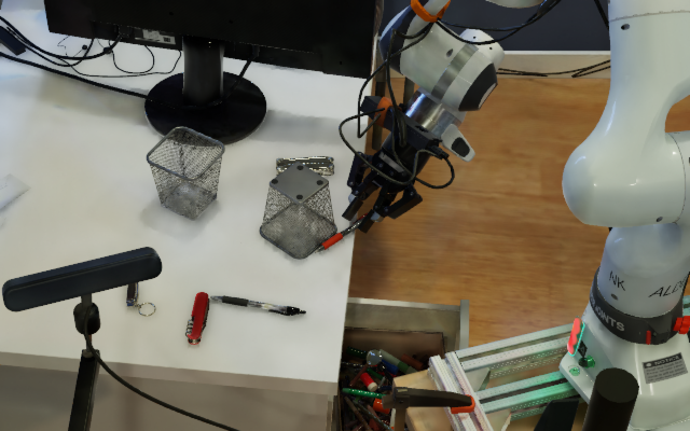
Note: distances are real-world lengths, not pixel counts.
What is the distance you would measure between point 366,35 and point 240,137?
0.931 ft

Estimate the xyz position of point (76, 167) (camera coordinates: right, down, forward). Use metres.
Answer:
(-0.444, -0.079, 2.252)

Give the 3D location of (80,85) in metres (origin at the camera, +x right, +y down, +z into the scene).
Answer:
(-0.465, -0.228, 2.399)

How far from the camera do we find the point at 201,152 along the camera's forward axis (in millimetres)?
2177

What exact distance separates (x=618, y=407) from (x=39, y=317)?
3.620 feet

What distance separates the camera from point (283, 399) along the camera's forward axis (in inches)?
82.60

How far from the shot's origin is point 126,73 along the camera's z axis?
7.960ft

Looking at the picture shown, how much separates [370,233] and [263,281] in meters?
1.118

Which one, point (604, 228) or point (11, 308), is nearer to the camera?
point (11, 308)

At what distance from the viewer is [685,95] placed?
1620mm

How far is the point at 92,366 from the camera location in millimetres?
1538

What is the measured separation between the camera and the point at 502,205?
128.80 inches

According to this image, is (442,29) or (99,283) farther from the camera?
(442,29)

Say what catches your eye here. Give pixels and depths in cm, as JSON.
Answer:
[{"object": "red pen", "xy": [332, 242], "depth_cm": 214.0}, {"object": "gray mesh pen holder", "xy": [181, 203], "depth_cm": 215.1}, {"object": "red pocket knife", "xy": [204, 308], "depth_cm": 202.6}]

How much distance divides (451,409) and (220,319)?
1.320 feet

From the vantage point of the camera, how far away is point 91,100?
2.372 meters

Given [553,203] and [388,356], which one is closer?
[388,356]

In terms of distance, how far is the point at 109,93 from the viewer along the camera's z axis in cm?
238.7
